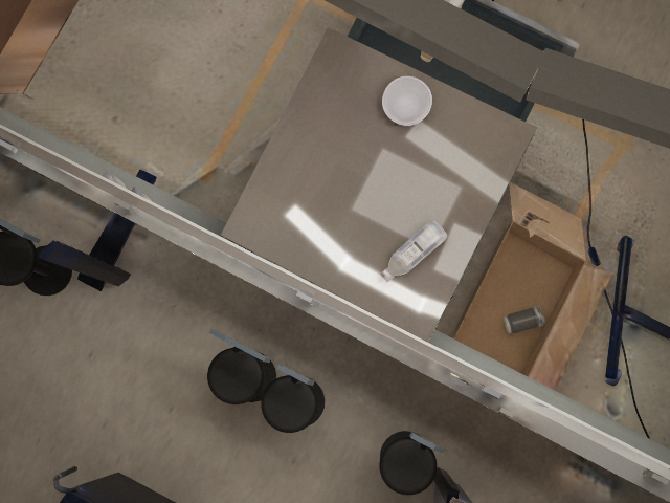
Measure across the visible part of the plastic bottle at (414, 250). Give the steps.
Actual size ≈ 20.1 cm
Edges: (383, 278), (441, 227)
Apparent size = sqrt((441 - 383)^2 + (278 - 227)^2) = 77 px
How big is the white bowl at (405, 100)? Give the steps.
Actual size ≈ 13.1 cm
Edges: (390, 118), (425, 83)
Apparent size = sqrt((425 - 390)^2 + (118 - 83)^2) = 49 px
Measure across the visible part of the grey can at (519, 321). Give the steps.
Actual size ≈ 12.5 cm
Edges: (505, 325), (543, 315)
Apparent size = sqrt((543 - 505)^2 + (325 - 315)^2) = 39 px
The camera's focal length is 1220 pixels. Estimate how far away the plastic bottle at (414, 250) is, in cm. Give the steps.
Depth = focal length * actual size / apparent size = 1220 * 20.1 / 77 = 318.5 cm
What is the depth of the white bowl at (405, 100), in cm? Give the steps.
Depth = focal length * actual size / apparent size = 1220 * 13.1 / 49 = 326.2 cm
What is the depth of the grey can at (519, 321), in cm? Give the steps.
Depth = focal length * actual size / apparent size = 1220 * 12.5 / 39 = 391.0 cm
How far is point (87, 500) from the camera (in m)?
3.37
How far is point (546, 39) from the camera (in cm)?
341.8
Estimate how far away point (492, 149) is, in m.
3.25
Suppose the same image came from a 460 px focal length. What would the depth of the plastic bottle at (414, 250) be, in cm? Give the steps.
Depth = focal length * actual size / apparent size = 460 * 20.1 / 77 = 120.1 cm
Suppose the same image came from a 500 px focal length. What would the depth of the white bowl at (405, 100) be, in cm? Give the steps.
Depth = focal length * actual size / apparent size = 500 * 13.1 / 49 = 133.7 cm
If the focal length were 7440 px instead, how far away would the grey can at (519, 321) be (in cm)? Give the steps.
Depth = focal length * actual size / apparent size = 7440 * 12.5 / 39 = 2384.6 cm
